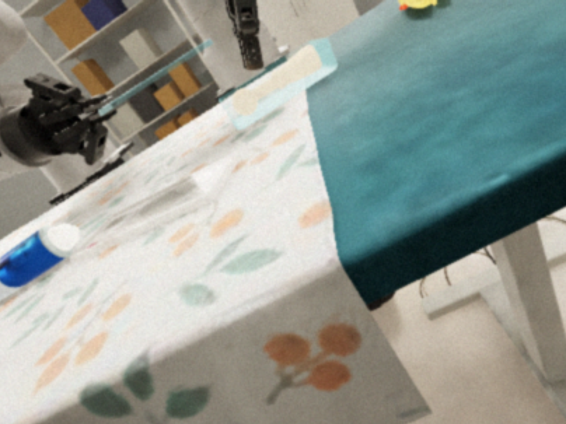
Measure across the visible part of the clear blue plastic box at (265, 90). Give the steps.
Real size: about 13.9 cm
Edge pixels: (228, 115), (331, 48)
Size in the image = sqrt((331 - 228)^2 + (115 - 48)^2) = 123 px
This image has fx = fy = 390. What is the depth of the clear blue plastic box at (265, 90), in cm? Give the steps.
Distance from the camera = focal length * real size / size in the image = 390 * 13.9 / 123 = 44.1 cm
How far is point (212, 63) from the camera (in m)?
0.825
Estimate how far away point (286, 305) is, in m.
0.167
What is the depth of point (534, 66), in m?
0.210
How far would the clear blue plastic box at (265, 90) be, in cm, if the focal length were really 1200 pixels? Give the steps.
Distance from the camera = focal length * real size / size in the image = 1200 * 13.9 / 123 = 135.6 cm
